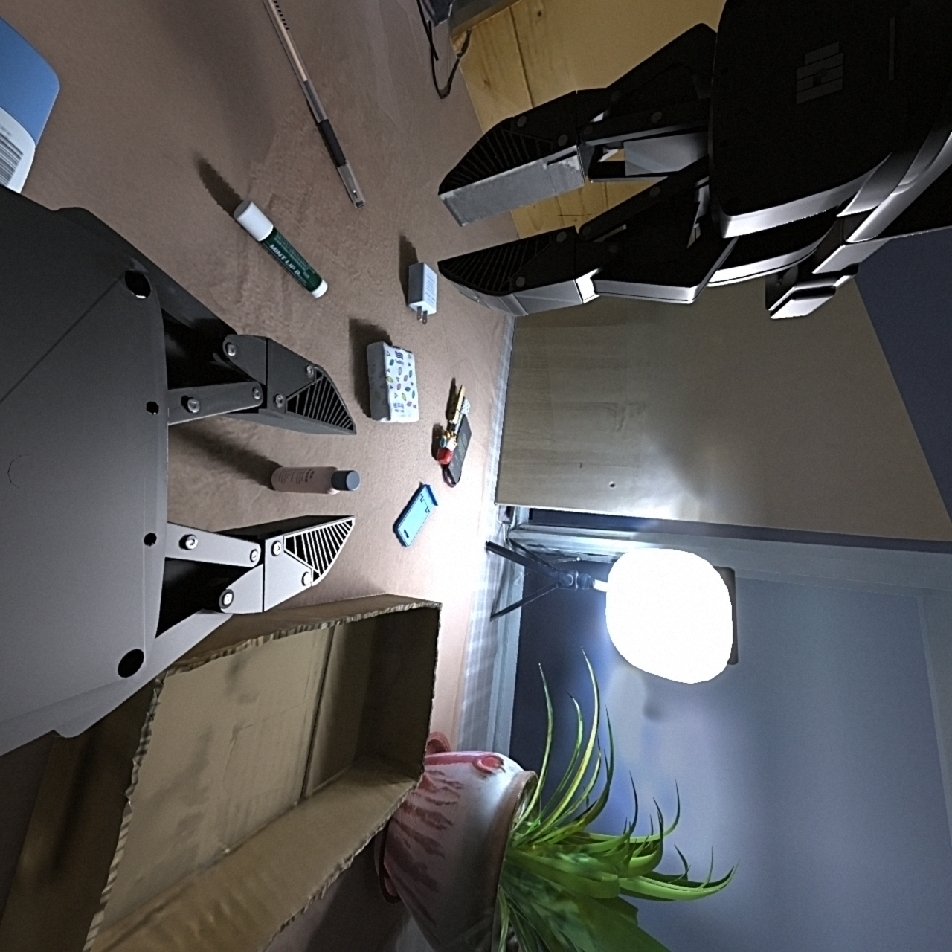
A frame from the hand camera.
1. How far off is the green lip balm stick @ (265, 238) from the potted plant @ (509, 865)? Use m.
0.607 m.
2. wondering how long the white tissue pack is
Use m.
0.079 m.
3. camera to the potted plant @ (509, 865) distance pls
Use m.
0.369 m.
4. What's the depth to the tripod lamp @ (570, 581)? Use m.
0.637 m.
